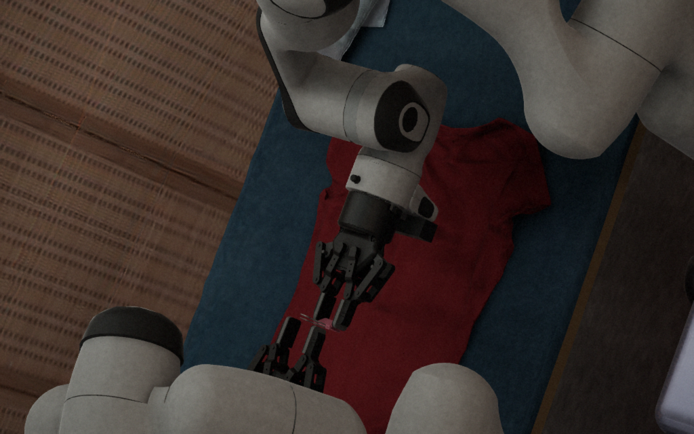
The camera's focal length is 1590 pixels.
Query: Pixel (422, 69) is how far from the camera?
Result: 6.7 feet
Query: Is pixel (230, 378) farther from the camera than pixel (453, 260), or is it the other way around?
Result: Pixel (453, 260)
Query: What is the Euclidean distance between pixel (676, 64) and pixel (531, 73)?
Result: 0.5 feet
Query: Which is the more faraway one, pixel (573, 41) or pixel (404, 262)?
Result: Pixel (404, 262)
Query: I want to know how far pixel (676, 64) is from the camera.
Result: 5.5 feet
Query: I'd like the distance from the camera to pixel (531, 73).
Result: 5.4 feet
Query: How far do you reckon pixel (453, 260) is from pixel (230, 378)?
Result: 2.4 feet
